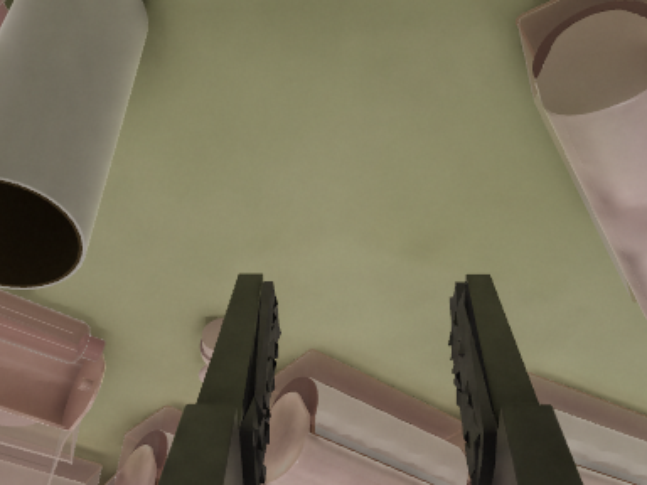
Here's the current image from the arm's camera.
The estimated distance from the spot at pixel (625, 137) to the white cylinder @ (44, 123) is 6.1 inches.
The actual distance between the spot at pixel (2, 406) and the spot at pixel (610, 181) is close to 11.1 inches.
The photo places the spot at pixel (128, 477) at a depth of 17.3 inches.
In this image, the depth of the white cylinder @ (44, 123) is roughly 8.4 inches.
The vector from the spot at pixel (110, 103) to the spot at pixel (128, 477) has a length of 10.2 inches.
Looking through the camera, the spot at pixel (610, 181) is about 9.9 inches away.
